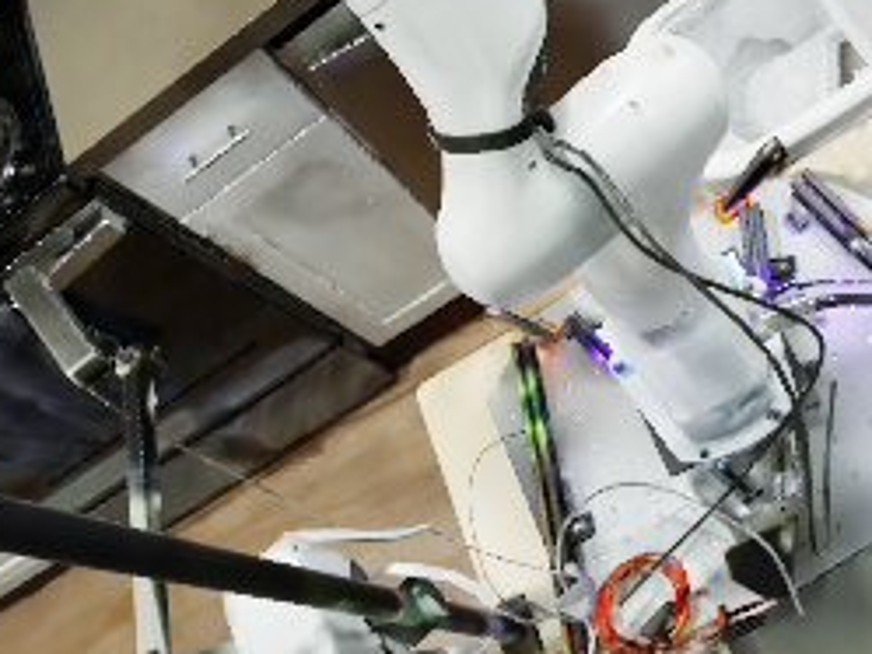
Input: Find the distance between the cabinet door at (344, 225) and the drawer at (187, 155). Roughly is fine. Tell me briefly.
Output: 0.3 meters
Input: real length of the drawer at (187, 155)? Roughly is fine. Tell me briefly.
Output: My estimate is 0.3 meters.
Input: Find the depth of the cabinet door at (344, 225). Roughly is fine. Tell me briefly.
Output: The depth is 1.7 meters.
